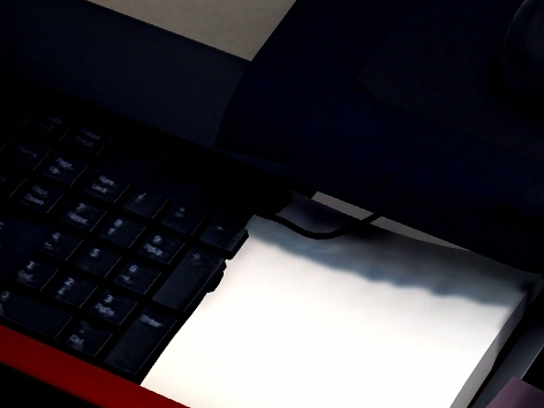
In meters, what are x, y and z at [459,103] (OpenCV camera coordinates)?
(0.075, -0.041, 0.901)

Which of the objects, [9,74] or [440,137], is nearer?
[440,137]

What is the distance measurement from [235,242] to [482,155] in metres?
0.118

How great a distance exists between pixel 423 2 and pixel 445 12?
1.1cm

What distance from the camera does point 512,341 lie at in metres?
0.908

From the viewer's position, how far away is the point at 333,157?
895 mm

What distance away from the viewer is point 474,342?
87.9 cm

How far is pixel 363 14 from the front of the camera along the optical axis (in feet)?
3.097

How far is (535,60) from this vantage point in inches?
34.97

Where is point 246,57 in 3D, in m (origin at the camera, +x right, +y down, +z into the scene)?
(-0.011, -0.061, 0.924)

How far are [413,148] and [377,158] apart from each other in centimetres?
1.5

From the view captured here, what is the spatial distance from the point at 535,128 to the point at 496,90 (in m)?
0.027

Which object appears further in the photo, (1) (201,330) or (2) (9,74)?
(2) (9,74)

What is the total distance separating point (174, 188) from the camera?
0.962 m

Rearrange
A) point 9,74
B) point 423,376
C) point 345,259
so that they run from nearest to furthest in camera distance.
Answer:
1. point 423,376
2. point 345,259
3. point 9,74

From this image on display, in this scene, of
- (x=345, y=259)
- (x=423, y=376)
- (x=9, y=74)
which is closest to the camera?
(x=423, y=376)

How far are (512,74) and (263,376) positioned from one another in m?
0.157

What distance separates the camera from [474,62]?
3.016ft

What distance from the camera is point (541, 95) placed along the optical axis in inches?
35.09

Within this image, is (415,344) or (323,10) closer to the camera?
(415,344)

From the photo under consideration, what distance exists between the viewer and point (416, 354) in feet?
2.886

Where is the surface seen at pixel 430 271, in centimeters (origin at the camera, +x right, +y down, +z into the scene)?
(6.5, 2.8, 92.0)

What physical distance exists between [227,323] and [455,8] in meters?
0.167
